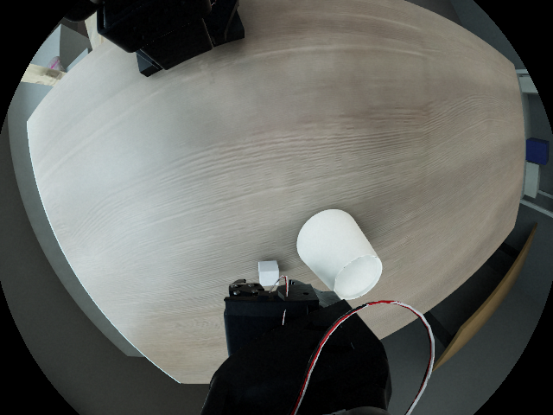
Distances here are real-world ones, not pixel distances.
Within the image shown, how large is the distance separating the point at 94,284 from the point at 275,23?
401mm

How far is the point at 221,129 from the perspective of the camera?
6.32 inches

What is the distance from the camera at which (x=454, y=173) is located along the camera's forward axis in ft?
0.70

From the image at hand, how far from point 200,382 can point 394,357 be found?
5.897 ft

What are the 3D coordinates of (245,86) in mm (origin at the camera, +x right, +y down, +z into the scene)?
(-27, -108, 151)

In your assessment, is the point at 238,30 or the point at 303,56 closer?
the point at 238,30

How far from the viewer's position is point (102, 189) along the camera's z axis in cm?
15.6

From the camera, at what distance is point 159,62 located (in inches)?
3.46

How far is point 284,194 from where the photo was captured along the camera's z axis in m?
0.19

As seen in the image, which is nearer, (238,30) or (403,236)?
(238,30)

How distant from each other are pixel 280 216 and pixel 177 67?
0.18 meters

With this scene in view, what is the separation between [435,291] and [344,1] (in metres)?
0.52

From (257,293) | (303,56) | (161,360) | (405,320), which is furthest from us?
(405,320)

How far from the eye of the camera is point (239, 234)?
0.636 feet

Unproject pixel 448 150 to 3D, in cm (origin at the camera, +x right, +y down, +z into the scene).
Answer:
(24.7, -8.1, 19.9)

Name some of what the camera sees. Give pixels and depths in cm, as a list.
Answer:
- white block [268,275]: 18.9 cm
- white container [347,253]: 14.1 cm

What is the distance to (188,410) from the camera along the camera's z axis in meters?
0.62

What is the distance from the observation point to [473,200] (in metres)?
0.24
